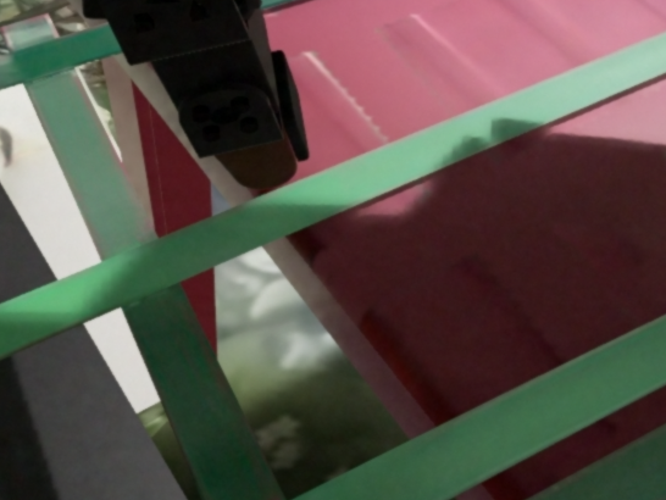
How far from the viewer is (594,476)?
0.778 ft

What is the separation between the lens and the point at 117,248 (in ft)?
0.95

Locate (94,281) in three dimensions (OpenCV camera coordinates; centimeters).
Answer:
(-6.0, 0.7, 28.3)

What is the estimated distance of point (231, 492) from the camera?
24.4cm

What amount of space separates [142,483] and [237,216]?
0.10 meters

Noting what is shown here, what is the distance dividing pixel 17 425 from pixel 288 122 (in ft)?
0.53

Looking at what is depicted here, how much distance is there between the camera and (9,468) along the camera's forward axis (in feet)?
1.15

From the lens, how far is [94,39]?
347mm

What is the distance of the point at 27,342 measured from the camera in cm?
27.3

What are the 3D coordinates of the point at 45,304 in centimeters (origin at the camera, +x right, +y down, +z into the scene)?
(-7.1, 1.3, 28.0)

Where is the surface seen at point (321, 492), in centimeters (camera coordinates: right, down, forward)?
(-0.2, 5.2, 24.0)

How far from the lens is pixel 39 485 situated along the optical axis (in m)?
0.34

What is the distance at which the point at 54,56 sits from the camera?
1.123 feet

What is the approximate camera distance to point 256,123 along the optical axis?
234 millimetres
